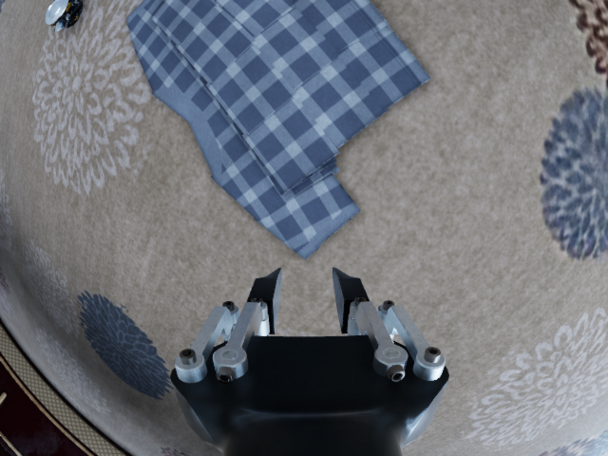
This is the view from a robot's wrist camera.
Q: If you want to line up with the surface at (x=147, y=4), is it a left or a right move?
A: Left
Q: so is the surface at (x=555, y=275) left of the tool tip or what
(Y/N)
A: N
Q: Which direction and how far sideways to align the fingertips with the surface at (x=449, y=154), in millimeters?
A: 162 millimeters to the right
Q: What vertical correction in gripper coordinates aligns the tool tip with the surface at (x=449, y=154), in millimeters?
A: 85 millimeters up
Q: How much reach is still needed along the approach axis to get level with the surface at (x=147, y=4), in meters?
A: 0.178 meters
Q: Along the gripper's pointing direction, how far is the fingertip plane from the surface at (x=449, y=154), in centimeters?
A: 11.8 centimeters
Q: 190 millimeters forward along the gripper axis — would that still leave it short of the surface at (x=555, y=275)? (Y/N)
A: N
